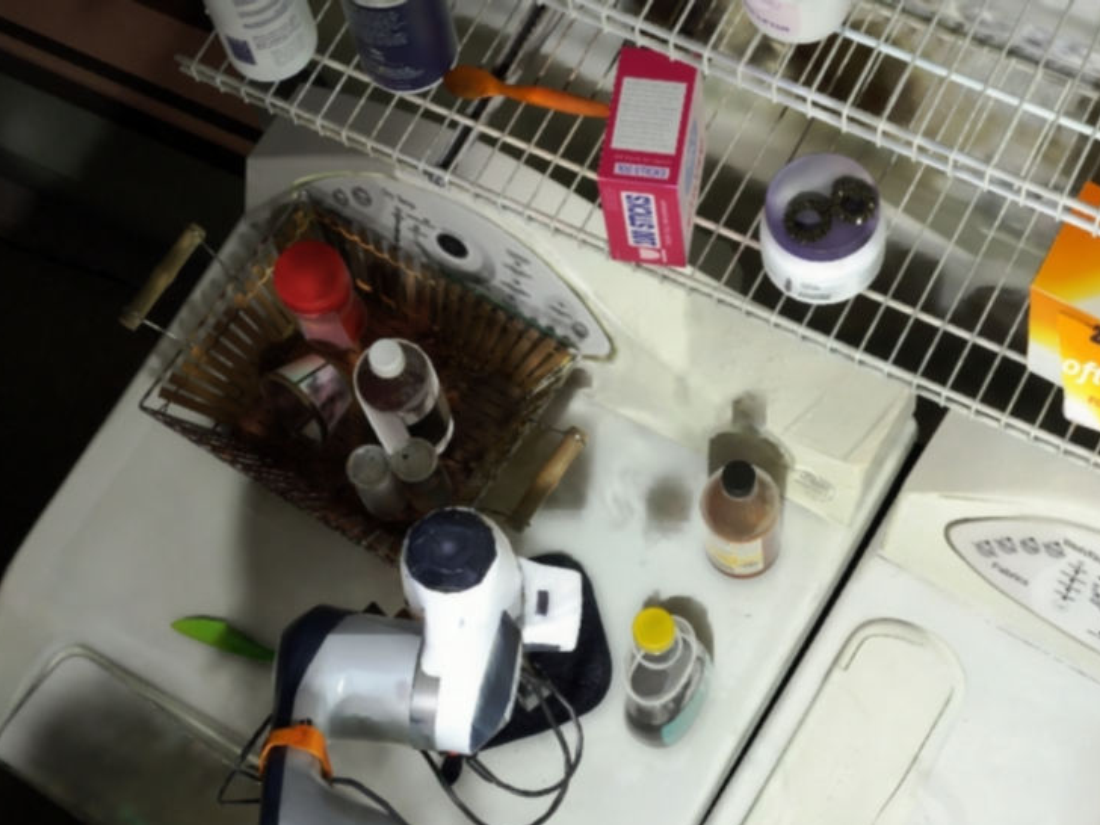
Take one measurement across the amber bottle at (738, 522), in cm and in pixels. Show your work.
Actual span: about 6.7 cm
Edge pixels: (702, 526), (779, 519)
Apparent span = sqrt((779 - 702)^2 + (526 - 519)^2) = 77 px
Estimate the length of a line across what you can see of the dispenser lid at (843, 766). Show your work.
Actual span: about 10.1 cm
Edge pixels: (792, 737), (892, 794)
Apparent span = sqrt((892 - 792)^2 + (794 - 737)^2) = 115 px
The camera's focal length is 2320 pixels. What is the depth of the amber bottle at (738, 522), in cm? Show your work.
Distance = focal length * actual span / apparent span = 2320 * 6.7 / 77 = 201.9 cm
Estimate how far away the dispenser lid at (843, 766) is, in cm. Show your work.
Distance = focal length * actual span / apparent span = 2320 * 10.1 / 115 = 203.8 cm
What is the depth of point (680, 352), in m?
2.11
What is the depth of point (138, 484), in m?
2.19
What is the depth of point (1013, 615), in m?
2.07
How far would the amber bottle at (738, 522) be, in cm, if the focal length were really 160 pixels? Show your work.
Distance = focal length * actual span / apparent span = 160 * 6.7 / 77 = 13.9 cm
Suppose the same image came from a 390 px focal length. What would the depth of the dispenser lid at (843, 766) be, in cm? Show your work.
Distance = focal length * actual span / apparent span = 390 * 10.1 / 115 = 34.3 cm
